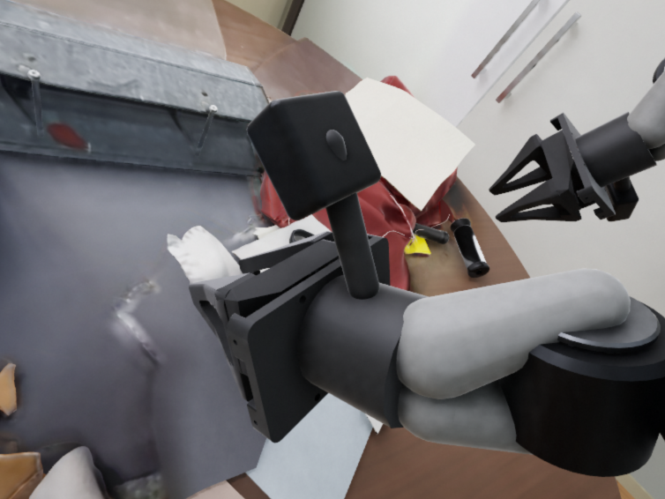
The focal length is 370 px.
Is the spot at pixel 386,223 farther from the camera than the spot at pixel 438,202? No
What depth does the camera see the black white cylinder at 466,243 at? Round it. Roughly 20 inches
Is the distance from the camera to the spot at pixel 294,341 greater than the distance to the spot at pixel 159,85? No
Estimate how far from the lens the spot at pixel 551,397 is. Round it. Roughly 5 inches
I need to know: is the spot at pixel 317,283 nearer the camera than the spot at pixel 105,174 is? Yes
